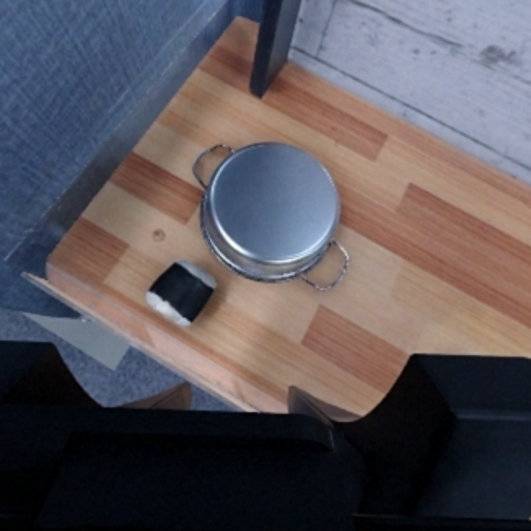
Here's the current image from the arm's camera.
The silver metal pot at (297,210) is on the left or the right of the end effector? From what I can see, right.
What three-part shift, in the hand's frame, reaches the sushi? 2.9 cm left, 2.5 cm up and 5.3 cm forward to get there.
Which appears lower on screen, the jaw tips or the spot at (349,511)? The spot at (349,511) is lower in the image.
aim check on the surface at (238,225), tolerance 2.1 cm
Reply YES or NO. NO.
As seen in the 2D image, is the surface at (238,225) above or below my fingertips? In the 2D image, the surface at (238,225) is above the fingertips.
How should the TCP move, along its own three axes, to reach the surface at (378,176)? Measured from the fingertips in gripper coordinates, the surface at (378,176) lies 10.2 cm right, 6.2 cm up and 14.9 cm forward.
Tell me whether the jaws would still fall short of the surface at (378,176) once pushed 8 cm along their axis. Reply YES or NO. YES.
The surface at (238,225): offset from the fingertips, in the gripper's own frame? Using the gripper's own axes, the move from the fingertips to the surface at (238,225) is 0.3 cm left, 4.8 cm up and 8.2 cm forward.
